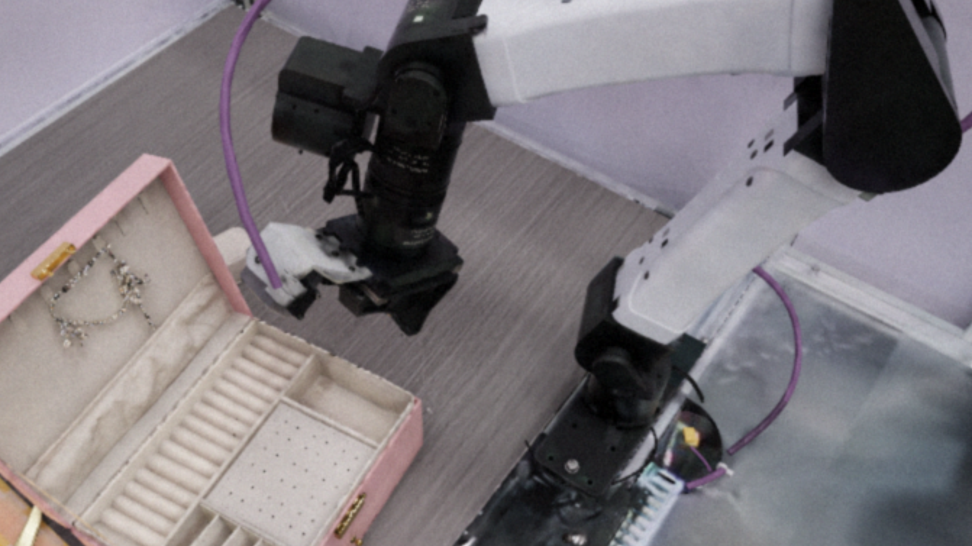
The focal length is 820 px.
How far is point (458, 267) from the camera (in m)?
0.625
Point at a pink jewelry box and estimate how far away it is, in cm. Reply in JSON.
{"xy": [94, 432], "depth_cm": 62.6}
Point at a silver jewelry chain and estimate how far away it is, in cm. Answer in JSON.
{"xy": [126, 271], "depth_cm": 60.5}
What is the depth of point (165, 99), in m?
1.014
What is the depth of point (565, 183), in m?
0.939
